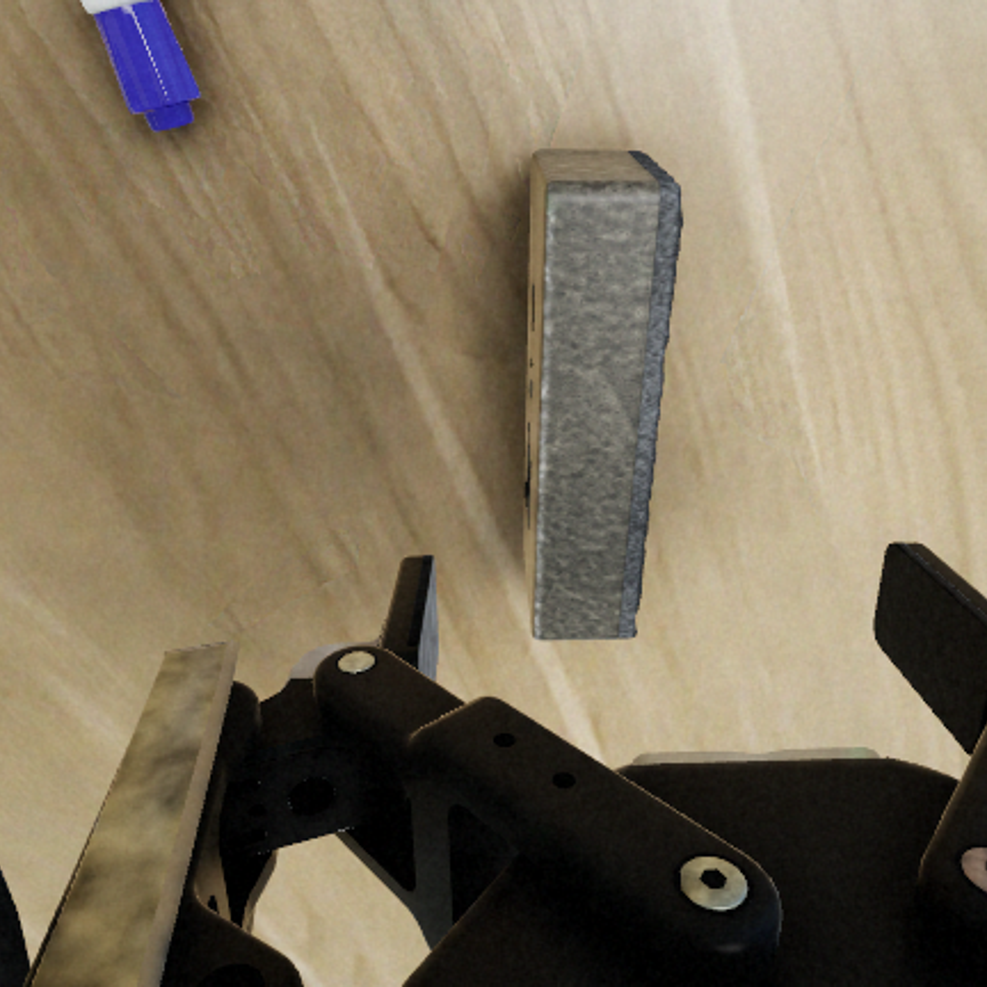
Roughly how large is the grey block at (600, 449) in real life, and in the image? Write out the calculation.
Physical span ≈ 12.7 cm
Opposite edges: (597, 639), (607, 150)
Span in the image = sqrt((607 - 597)^2 + (639 - 150)^2) = 489 px
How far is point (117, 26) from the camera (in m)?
0.183
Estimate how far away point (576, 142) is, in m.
0.215
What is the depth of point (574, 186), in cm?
17.4
